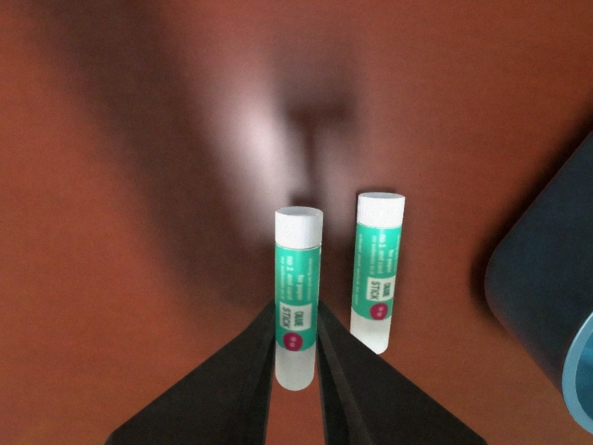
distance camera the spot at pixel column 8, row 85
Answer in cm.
11.9
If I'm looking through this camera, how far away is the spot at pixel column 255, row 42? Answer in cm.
11.3
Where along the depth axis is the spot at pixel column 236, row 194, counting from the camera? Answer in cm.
13.3
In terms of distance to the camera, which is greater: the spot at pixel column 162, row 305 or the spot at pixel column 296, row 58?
spot at pixel column 162, row 305
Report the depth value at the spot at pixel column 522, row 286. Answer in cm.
11.2
